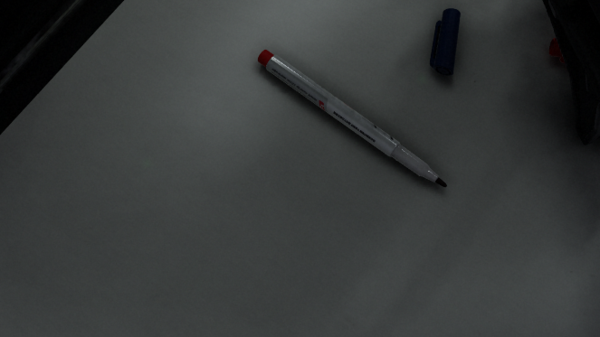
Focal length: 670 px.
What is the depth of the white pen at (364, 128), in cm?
40.0
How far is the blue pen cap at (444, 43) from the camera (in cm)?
43.3
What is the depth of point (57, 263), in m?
0.381
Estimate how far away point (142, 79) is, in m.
0.414
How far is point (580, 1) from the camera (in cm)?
32.1
